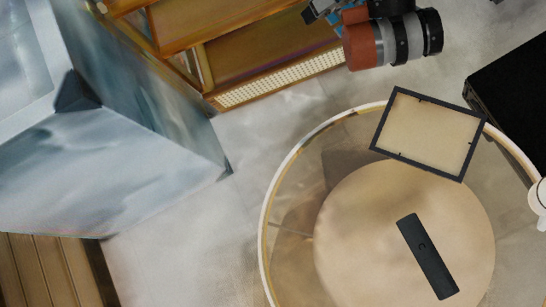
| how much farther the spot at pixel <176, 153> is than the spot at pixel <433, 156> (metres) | 0.27 |
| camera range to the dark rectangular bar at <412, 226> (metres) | 1.09 |
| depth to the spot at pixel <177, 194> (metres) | 1.68 |
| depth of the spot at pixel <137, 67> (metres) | 1.35 |
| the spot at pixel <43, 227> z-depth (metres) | 1.43 |
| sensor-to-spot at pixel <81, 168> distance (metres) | 1.23 |
